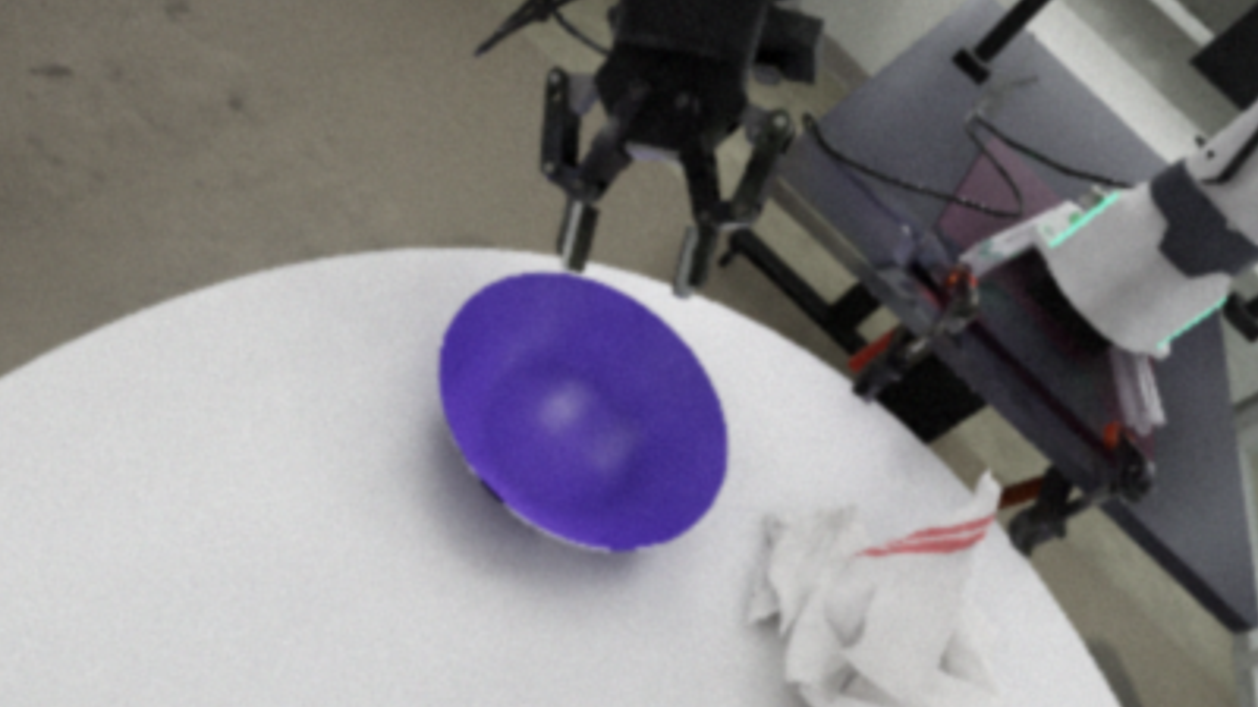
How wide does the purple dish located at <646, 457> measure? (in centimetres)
20.0 cm
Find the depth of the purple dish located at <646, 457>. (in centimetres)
54.9 cm
